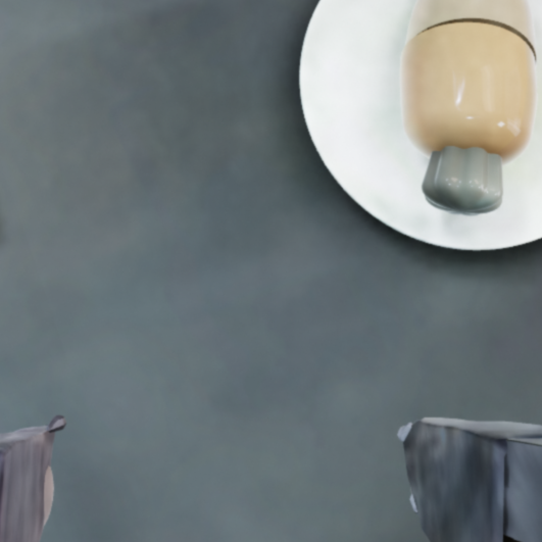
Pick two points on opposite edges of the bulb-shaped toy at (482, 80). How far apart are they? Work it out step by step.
Physical size ≈ 3.5 cm
Edge pixels: (400, 80), (536, 80)
Size in the image = 536 - 400 = 136 px
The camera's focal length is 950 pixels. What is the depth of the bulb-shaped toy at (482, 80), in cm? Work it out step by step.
Distance = focal length * physical size / size in the image = 950 * 3.5 / 136 = 24.4 cm
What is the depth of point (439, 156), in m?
0.251
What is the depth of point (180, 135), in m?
0.287
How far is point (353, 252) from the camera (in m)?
0.281
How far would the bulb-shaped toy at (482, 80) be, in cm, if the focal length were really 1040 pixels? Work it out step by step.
Distance = focal length * physical size / size in the image = 1040 * 3.5 / 136 = 26.8 cm
